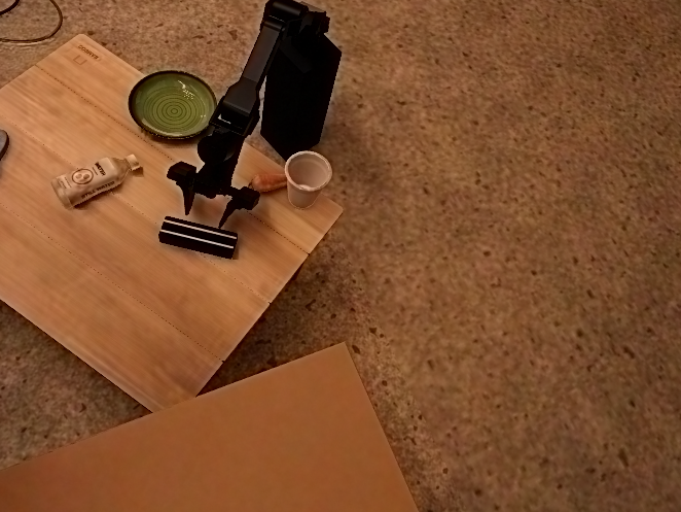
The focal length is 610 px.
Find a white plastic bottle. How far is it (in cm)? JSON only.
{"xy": [69, 194], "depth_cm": 126.9}
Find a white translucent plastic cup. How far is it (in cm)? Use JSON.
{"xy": [311, 177], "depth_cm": 143.7}
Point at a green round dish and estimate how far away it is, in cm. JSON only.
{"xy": [185, 100], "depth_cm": 149.4}
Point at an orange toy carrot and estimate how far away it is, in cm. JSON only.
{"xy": [265, 184], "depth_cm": 140.7}
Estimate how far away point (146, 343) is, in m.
1.218
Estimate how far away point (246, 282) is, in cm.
132.3
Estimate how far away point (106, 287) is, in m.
1.250
